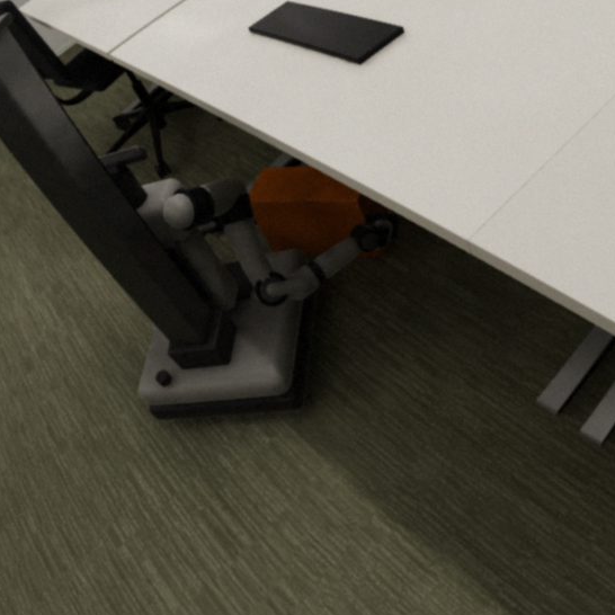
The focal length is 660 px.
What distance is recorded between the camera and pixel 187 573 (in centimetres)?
164.4

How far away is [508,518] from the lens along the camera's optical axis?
55.67 inches

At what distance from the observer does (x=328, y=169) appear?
107.5 cm

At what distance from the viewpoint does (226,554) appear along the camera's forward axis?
1.64 m

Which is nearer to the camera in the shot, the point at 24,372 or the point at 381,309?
the point at 381,309

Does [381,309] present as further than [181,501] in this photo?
Yes

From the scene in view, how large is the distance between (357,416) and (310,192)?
2.246ft

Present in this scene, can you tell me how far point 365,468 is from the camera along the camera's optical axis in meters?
1.64

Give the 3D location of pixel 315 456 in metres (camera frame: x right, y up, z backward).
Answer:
(0.017, -0.393, -1.714)

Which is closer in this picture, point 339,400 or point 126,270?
point 126,270

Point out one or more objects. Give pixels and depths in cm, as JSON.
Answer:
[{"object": "keyboard", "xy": [315, 35], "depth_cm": 133.7}]

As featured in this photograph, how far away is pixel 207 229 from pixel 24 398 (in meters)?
0.98

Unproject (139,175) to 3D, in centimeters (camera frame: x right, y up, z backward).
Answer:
(-77.9, 59.2, -291.2)

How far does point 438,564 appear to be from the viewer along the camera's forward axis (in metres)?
1.42

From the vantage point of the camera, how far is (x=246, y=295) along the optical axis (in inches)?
74.07

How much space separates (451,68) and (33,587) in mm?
1831

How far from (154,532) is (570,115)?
4.928ft

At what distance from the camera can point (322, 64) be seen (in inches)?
50.30
